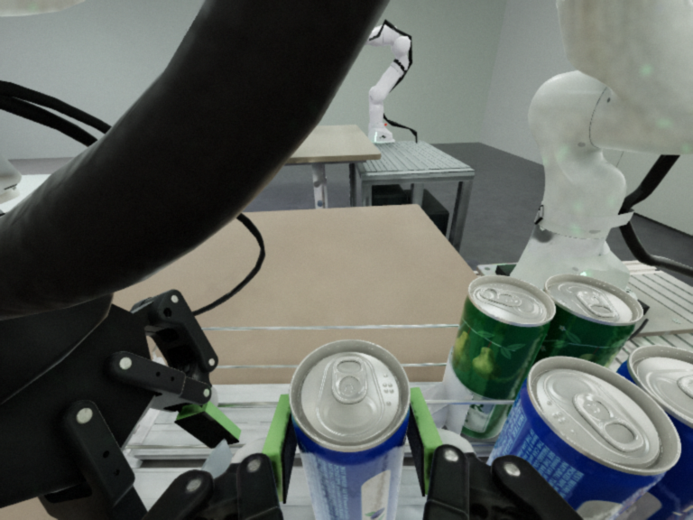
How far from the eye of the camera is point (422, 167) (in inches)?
64.30

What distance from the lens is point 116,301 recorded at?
0.42 m

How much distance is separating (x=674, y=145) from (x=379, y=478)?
530 mm

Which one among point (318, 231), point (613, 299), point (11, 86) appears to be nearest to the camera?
point (11, 86)

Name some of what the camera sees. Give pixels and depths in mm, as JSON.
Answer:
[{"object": "green beverage can", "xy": [496, 354], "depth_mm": 185}, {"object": "blue beverage can", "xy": [369, 396], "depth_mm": 121}]

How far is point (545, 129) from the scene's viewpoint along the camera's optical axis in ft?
1.59

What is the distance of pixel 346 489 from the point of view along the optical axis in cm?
11.7

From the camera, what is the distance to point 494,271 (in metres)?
0.69

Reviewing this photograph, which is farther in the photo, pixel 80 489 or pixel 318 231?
pixel 318 231

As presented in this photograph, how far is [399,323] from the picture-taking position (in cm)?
37.1

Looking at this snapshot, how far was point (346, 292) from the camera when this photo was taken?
42.9cm

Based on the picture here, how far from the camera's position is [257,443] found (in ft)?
0.39

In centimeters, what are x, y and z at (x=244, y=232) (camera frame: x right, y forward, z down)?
(-21.9, 61.9, -5.9)

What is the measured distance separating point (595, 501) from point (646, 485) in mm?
20

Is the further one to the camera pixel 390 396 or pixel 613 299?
pixel 613 299

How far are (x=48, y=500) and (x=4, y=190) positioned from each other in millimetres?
126

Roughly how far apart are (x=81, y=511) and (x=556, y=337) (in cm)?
26.0

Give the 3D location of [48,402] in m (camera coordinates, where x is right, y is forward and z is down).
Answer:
(-0.112, 0.108, 0.053)
